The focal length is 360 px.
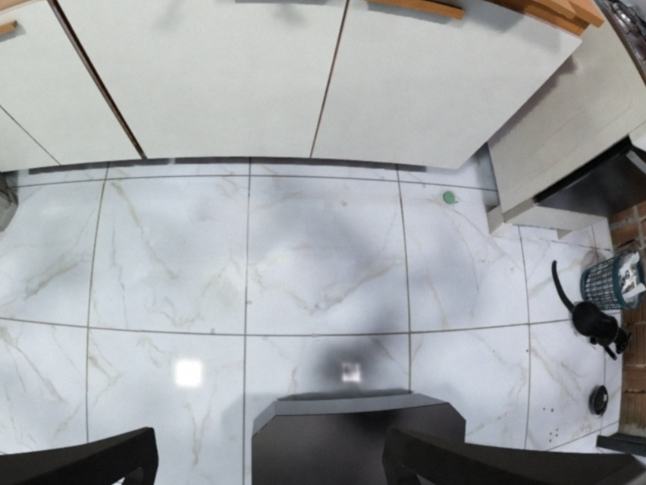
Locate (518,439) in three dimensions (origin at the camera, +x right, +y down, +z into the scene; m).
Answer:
(0.820, 0.759, 1.140)

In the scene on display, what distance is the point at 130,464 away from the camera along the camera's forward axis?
0.067 m

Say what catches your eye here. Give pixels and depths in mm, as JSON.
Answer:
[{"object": "cabinet door", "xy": [211, 37], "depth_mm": 581}, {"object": "oven door", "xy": [601, 193], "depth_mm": 929}, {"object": "waste basket", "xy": [629, 277], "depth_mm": 1119}, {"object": "counter door", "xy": [422, 90], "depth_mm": 773}]

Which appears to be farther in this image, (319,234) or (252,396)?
(319,234)

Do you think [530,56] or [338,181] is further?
[338,181]

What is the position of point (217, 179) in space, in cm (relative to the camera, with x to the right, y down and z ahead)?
(-37.1, -22.7, 121.2)

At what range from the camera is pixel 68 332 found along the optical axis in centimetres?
97.9

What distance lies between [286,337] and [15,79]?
1069 mm

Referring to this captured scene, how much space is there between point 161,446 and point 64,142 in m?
1.020

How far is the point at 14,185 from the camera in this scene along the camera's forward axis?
3.516 ft

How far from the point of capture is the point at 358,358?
1.129 m

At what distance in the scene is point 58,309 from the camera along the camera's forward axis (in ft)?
3.253

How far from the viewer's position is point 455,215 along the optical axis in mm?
1331

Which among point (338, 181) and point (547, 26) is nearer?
point (547, 26)

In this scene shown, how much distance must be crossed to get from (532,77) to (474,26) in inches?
9.35

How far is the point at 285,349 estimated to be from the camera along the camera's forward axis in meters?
1.097

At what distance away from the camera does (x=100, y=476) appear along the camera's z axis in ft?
0.171

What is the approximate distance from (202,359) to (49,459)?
110.8 centimetres
